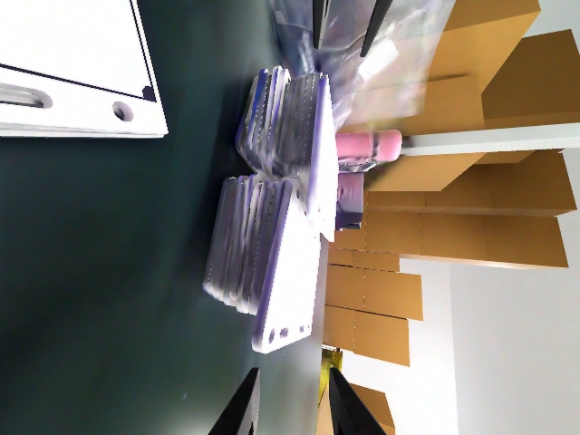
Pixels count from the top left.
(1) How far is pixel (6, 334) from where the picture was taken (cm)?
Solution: Somewhere near 6.7 centimetres.
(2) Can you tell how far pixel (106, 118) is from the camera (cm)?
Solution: Depth: 7.7 centimetres.
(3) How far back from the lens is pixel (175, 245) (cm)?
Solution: I'd say 13.1 centimetres.
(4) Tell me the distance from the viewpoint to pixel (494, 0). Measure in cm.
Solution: Roughly 49.6 centimetres.
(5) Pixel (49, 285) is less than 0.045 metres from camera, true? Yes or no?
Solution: No.
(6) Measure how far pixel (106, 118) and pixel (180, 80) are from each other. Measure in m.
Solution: It's about 0.074 metres.
